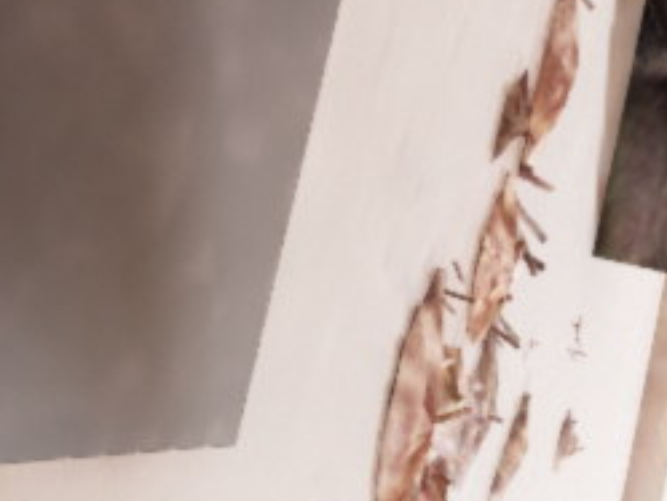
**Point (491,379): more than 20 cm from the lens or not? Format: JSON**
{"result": true}

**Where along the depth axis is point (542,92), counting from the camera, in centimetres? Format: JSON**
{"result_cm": 37.9}

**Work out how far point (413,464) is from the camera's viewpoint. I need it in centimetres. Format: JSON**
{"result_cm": 33.1}

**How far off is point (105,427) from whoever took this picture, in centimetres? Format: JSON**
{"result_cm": 19.4}

